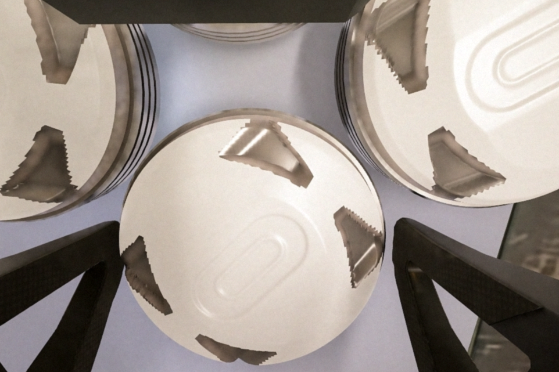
Query: Can you tell me the distance from the gripper's fingers to the spot at (146, 127)?
A. 2 cm
B. 5 cm
C. 11 cm
D. 23 cm
Result: B. 5 cm
Query: Find the left/right offset of the spot at (457, 210) relative to the tips of the gripper.
A. left: 8 cm
B. right: 8 cm
Result: B. right: 8 cm
Query: Give me the range from the camera to the spot at (269, 90).
A. 12 cm
B. 18 cm
Result: A. 12 cm
